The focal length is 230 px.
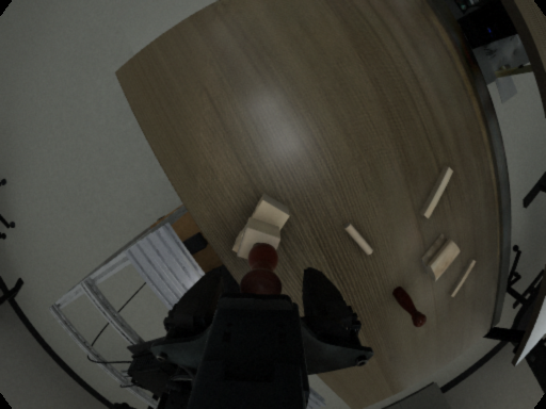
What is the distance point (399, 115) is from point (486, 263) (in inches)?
12.49

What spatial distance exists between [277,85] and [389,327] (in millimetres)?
370

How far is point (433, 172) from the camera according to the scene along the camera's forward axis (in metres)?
0.229

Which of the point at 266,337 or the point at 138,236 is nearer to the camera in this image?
the point at 266,337

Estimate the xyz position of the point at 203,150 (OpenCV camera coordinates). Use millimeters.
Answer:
(-72, -56, 224)

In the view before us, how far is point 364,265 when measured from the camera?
0.259 meters

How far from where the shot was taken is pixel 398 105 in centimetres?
21.1

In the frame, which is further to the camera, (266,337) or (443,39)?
(443,39)

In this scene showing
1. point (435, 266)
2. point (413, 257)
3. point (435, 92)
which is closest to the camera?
point (435, 92)

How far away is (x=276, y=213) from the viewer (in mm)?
210

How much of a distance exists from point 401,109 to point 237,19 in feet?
0.672

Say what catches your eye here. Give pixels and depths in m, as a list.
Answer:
- dark red wooden pin (403,297): 0.246 m
- wooden round dowel (365,247): 0.243 m
- wooden square stick (445,173): 0.221 m
- wooden block (268,208): 0.209 m
- cube (259,233): 0.184 m
- dark red wooden peg (265,262): 0.162 m

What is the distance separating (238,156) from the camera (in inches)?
8.89

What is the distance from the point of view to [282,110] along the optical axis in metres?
0.214

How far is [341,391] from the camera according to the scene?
339 millimetres

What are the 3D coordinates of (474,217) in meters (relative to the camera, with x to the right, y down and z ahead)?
(0.297, 0.020, 0.245)

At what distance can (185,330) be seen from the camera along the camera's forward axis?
91 mm

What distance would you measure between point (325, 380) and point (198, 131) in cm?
44.8
